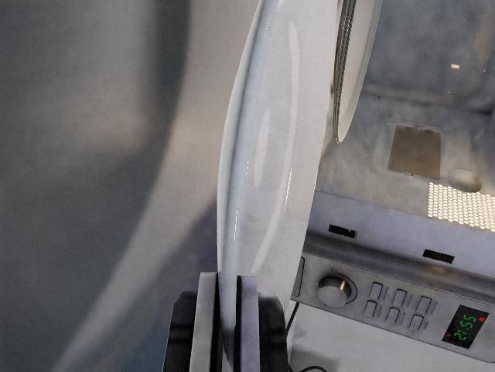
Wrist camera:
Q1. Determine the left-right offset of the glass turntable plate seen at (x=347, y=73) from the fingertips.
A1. Right: 10.6 centimeters

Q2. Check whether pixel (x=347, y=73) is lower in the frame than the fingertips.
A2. No

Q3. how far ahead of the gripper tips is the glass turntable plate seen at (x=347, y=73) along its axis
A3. About 31.3 centimeters

